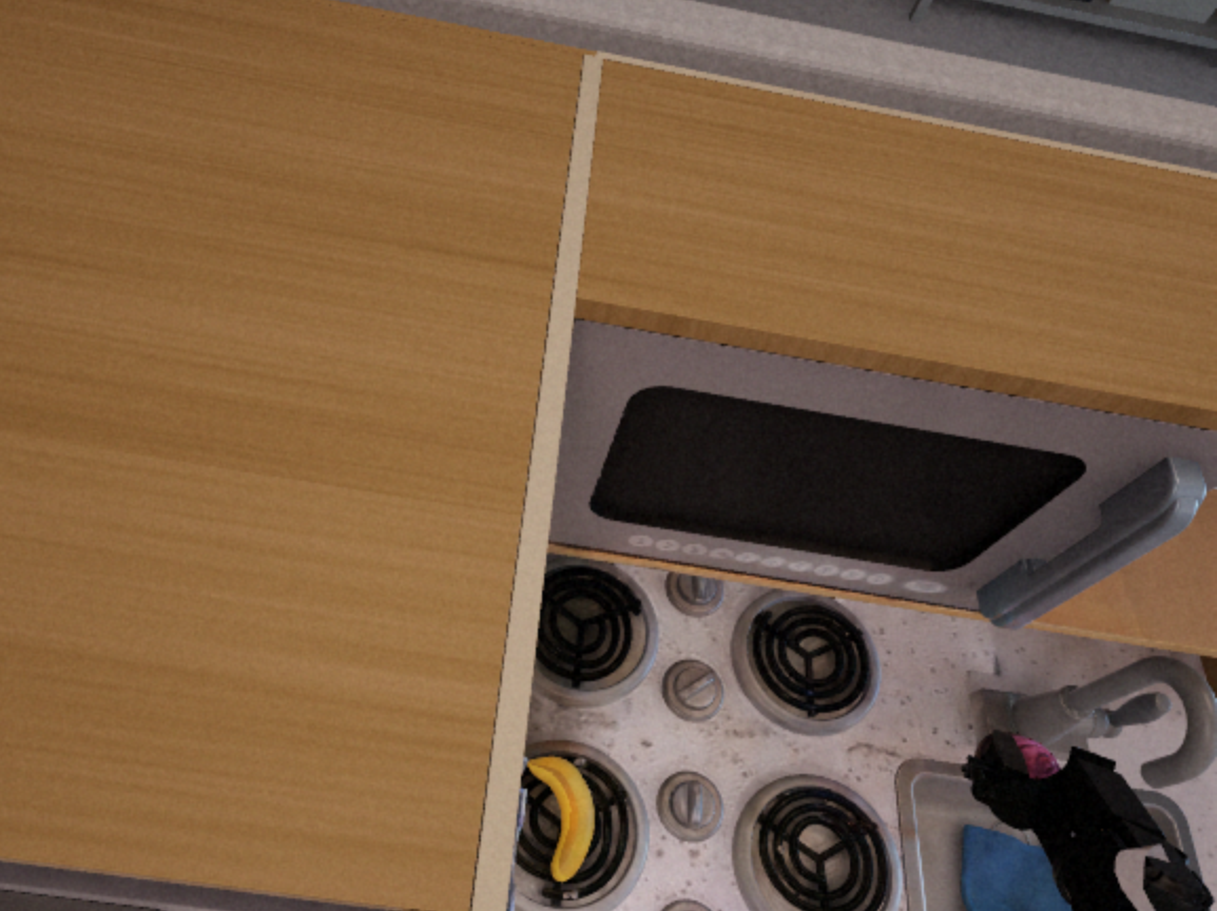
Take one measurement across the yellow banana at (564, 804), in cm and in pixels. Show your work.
True size ≈ 7.9 cm
Edge pixels: (554, 757), (579, 868)
Size in the image = sqrt((579 - 554)^2 + (868 - 757)^2) = 114 px
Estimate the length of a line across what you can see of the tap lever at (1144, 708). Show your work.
True size ≈ 5.5 cm
Edge pixels: (1111, 725), (1168, 697)
Size in the image = sqrt((1168 - 1111)^2 + (725 - 697)^2) = 64 px
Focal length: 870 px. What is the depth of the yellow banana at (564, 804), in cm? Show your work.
Depth = focal length * true size / size in the image = 870 * 7.9 / 114 = 60.3 cm
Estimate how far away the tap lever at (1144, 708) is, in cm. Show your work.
Depth = focal length * true size / size in the image = 870 * 5.5 / 64 = 74.8 cm
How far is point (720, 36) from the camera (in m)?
0.493
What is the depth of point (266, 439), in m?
0.288
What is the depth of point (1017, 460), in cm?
41.3
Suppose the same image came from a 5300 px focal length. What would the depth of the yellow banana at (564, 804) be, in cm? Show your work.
Depth = focal length * true size / size in the image = 5300 * 7.9 / 114 = 367.3 cm
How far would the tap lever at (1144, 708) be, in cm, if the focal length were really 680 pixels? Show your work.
Depth = focal length * true size / size in the image = 680 * 5.5 / 64 = 58.4 cm
